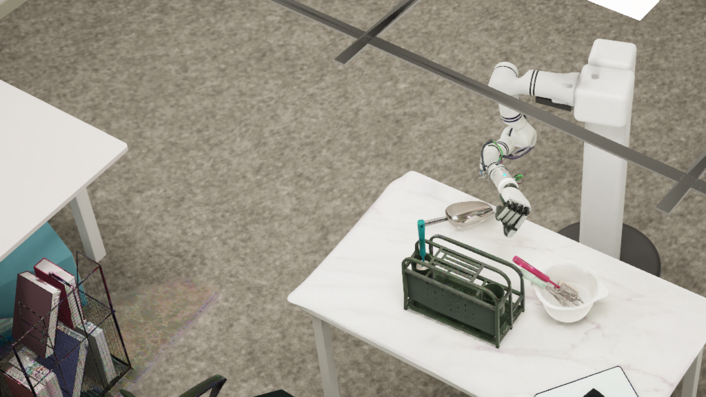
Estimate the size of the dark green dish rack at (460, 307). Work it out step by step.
Actual size ≈ 42.8 cm
Opposite edges: (401, 262), (521, 312)
Size in pixels = sqrt((521 - 401)^2 + (312 - 262)^2) = 130 px
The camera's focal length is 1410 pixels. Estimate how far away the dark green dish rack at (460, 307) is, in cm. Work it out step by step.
Distance = focal length * actual size / size in pixels = 1410 * 42.8 / 130 = 464.2 cm
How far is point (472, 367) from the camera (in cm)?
440.7
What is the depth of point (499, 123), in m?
6.213
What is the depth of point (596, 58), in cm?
451.8
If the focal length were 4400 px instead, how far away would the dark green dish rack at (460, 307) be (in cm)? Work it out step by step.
Distance = focal length * actual size / size in pixels = 4400 * 42.8 / 130 = 1448.6 cm
